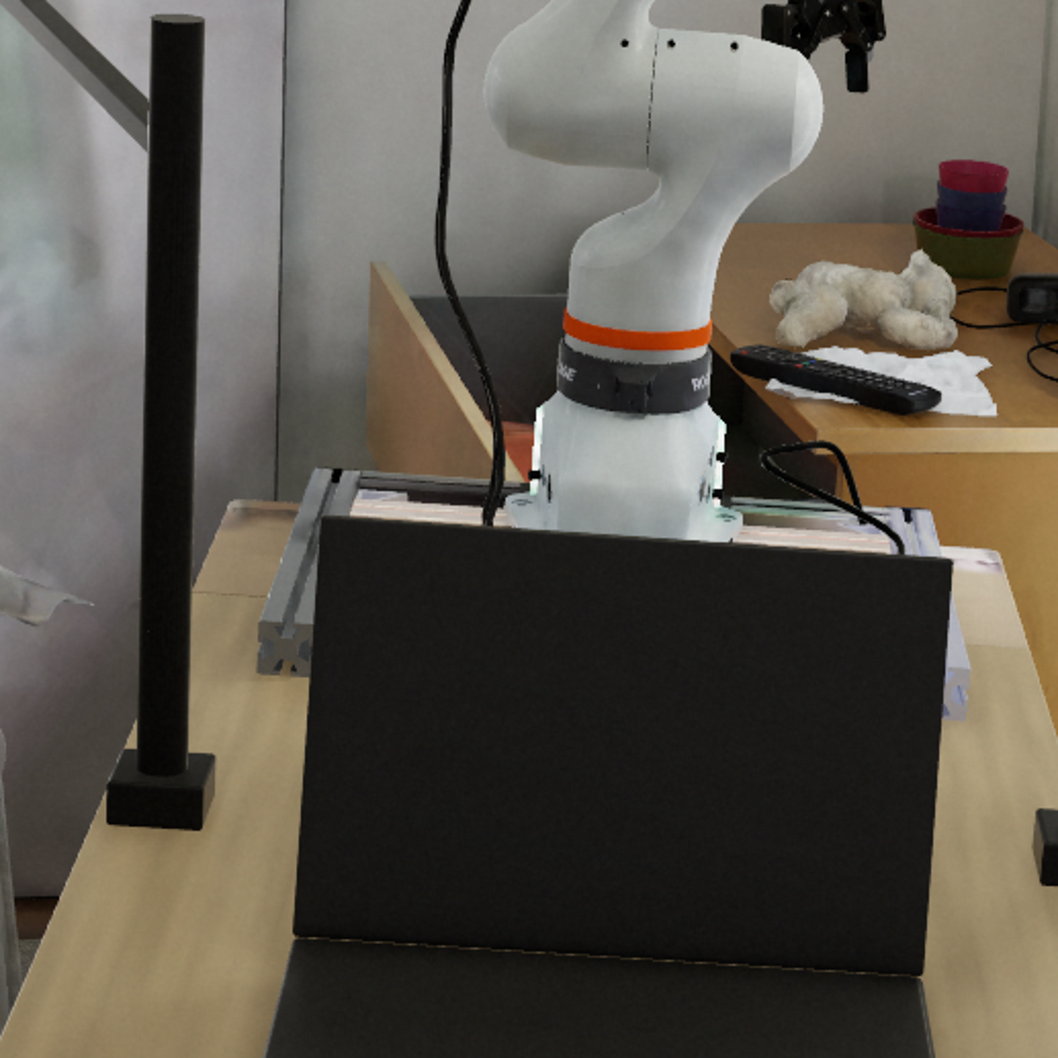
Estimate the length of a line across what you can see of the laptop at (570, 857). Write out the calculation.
Real span ≈ 36.0 cm
Endpoints: (298, 841), (931, 879)
Span in pixels = √((931 - 298)² + (879 - 841)²) = 634 px
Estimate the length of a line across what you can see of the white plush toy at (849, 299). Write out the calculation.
Real span ≈ 18.3 cm
Endpoints: (769, 299), (955, 299)
Span in pixels = 955 - 769 = 186 px
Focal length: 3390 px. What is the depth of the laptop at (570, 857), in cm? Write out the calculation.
Depth = focal length · real span / span in pixels = 3390 · 36.0 / 634 = 192.5 cm
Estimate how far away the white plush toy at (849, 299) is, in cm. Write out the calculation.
Depth = focal length · real span / span in pixels = 3390 · 18.3 / 186 = 333.5 cm
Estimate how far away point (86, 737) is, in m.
3.742
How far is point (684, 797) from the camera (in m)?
1.926
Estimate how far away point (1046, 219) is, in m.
3.880
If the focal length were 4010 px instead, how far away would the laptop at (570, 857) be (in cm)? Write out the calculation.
Depth = focal length · real span / span in pixels = 4010 · 36.0 / 634 = 227.7 cm
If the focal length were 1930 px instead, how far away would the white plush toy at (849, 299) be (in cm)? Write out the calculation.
Depth = focal length · real span / span in pixels = 1930 · 18.3 / 186 = 189.9 cm
